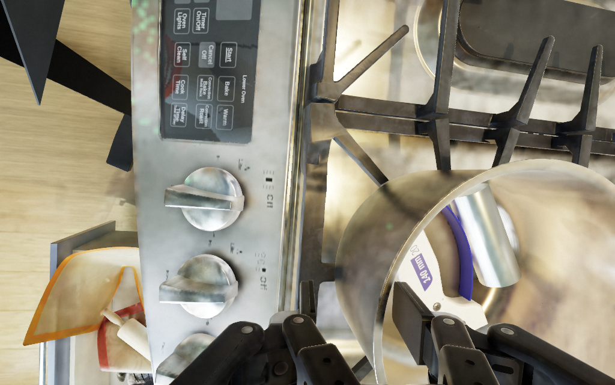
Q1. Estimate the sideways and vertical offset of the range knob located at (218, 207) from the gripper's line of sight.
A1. Left by 0.087 m and up by 0.037 m

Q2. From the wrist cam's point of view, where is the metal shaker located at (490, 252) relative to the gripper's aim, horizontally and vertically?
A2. Right by 0.118 m and up by 0.000 m

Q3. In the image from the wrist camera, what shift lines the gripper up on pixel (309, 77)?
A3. Left by 0.020 m and up by 0.136 m

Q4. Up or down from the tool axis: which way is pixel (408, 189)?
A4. Up

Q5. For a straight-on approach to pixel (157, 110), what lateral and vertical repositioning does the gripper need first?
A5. Left by 0.149 m and up by 0.112 m

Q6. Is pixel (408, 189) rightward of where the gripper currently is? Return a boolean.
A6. True

